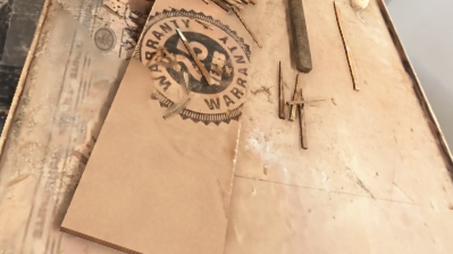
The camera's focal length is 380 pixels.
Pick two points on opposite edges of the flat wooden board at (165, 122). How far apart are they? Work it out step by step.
Real span ≈ 15.7 cm
Edge pixels: (113, 101), (237, 152)
Span in pixels = sqrt((237 - 113)^2 + (152 - 101)^2) = 134 px
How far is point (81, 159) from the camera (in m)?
0.402
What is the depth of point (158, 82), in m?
0.470
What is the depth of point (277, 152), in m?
0.494
